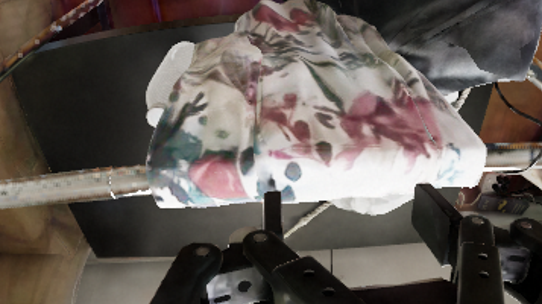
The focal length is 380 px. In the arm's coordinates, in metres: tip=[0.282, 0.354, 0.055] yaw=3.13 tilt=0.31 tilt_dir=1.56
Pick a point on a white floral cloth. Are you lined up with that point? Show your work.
White floral cloth: pixel (301, 84)
Where the gripper would land: (334, 151)
Gap right in the image: about -0.013 m
Gap up in the image: about 0.015 m
Image right, in the arm's axes = (cos(yaw), sin(yaw)) = (cos(3.13), sin(3.13)) = (-1.000, 0.012)
Image up, in the arm's axes = (-sin(yaw), cos(yaw)) = (-0.012, -1.000)
Move = gap right * image right + gap up * image up = -0.013 * (-1.000, 0.012) + 0.015 * (-0.012, -1.000) = (0.013, -0.015) m
New position = tip + move = (0.282, 0.354) + (0.013, -0.015) = (0.295, 0.339) m
Distance to move = sqrt(0.013^2 + (-0.015)^2) = 0.01985 m
Lined up (within 0.02 m)? 0.01985 < 0.02, so yes
